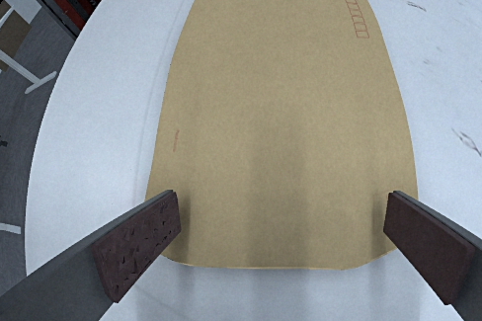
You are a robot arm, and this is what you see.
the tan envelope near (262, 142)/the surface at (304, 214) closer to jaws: surface at (304, 214)
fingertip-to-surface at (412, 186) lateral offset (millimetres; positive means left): -77
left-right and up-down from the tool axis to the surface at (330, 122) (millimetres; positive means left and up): [-27, 40]
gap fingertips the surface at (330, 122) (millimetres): 64
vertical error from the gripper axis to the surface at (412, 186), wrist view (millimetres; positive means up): 7
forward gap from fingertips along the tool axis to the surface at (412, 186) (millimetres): 26
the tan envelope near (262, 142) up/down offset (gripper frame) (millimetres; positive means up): 28
